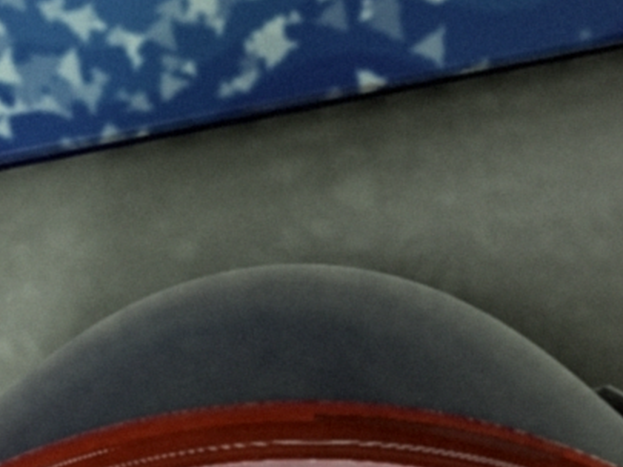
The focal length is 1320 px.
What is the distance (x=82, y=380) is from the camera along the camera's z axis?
0.314 feet

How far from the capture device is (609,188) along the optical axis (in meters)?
0.158

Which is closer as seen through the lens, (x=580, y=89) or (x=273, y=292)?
(x=273, y=292)

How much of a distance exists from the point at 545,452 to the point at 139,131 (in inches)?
2.68

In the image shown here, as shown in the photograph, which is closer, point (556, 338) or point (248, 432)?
point (248, 432)

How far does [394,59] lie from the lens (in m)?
0.132

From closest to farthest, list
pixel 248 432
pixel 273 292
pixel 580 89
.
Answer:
pixel 248 432, pixel 273 292, pixel 580 89

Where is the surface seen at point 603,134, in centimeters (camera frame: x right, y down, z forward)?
(3.5, -1.2, 15.7)

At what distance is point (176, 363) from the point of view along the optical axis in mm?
92

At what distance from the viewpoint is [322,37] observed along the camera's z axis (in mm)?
131

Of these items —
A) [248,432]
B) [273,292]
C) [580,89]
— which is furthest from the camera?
[580,89]

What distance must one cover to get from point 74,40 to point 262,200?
3.5 centimetres

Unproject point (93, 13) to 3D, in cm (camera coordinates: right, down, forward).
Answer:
(-2.2, -2.2, 13.1)

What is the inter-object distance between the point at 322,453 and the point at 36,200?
0.089 m

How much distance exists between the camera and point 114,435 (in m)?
0.077

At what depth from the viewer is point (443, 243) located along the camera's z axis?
15.9 cm

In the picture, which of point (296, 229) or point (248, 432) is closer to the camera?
point (248, 432)

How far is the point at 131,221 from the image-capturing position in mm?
158

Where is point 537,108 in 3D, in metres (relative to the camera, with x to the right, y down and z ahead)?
(0.027, -0.015, 0.156)

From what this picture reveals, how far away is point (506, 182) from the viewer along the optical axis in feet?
0.517

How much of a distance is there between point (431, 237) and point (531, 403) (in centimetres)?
7.2

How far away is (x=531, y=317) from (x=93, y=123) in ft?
0.198
